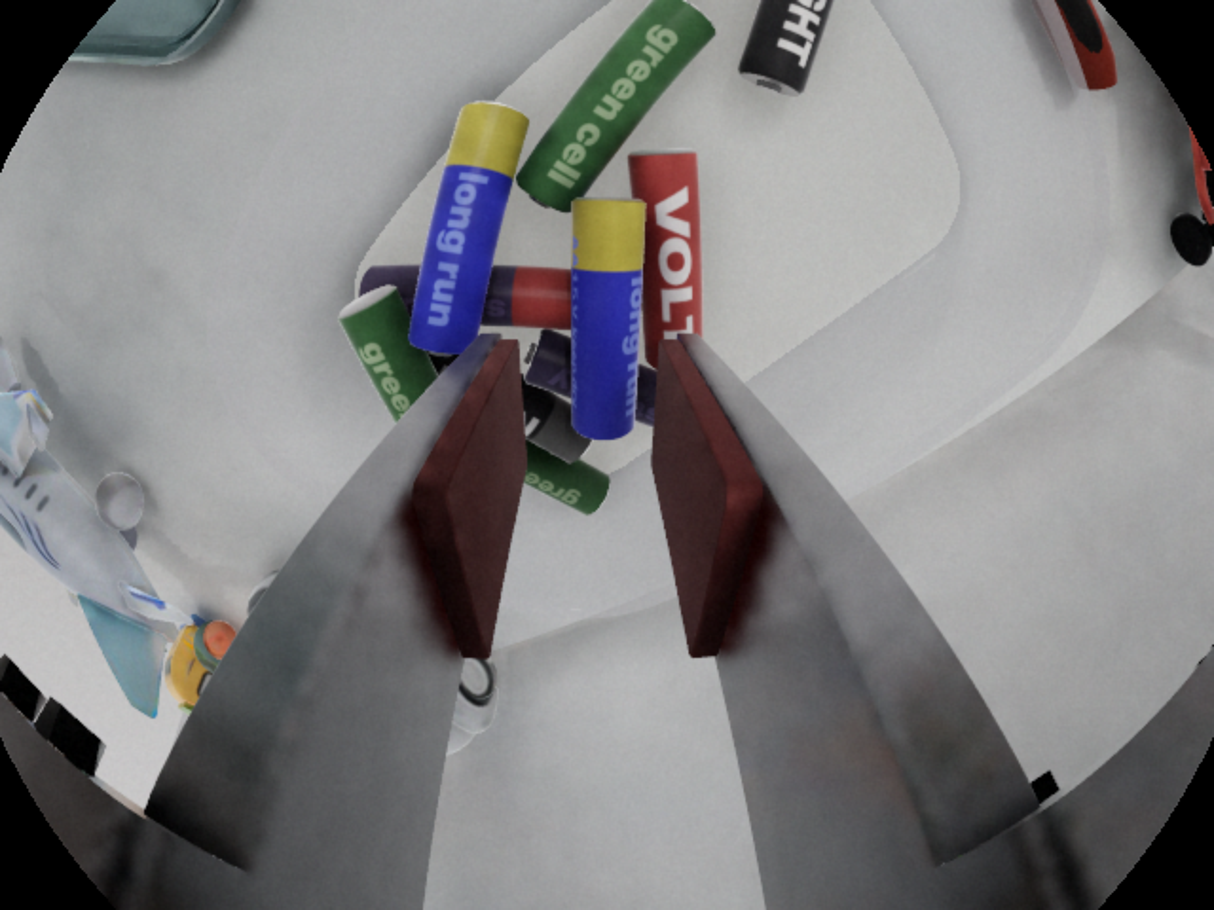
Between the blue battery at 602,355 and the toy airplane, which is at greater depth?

When the blue battery at 602,355 and the toy airplane are compared by camera distance, the farther is the toy airplane.

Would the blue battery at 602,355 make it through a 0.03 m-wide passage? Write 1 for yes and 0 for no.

1

